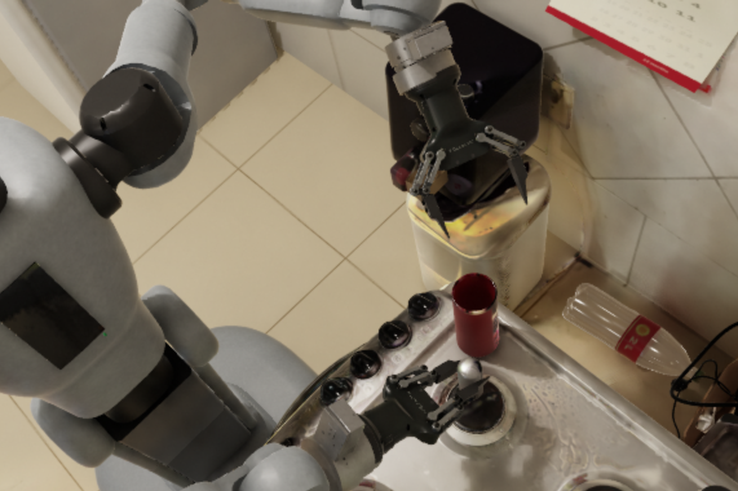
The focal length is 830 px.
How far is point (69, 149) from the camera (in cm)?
89.8
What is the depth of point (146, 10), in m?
1.03
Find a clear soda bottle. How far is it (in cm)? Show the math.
Pixel: (650, 341)
Opposite edges: (616, 351), (640, 313)
Span in the image = sqrt((640 - 616)^2 + (351 - 313)^2) = 45 px
Real span: about 10.2 cm
Distance = focal length * real span / span in the image = 830 * 10.2 / 45 = 188.1 cm
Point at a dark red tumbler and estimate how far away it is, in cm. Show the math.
Pixel: (471, 291)
Opposite edges: (453, 315), (497, 313)
Span in the image = sqrt((497 - 453)^2 + (315 - 313)^2) = 44 px
Real span: about 5.5 cm
Distance = focal length * real span / span in the image = 830 * 5.5 / 44 = 103.8 cm
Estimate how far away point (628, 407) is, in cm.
108.6
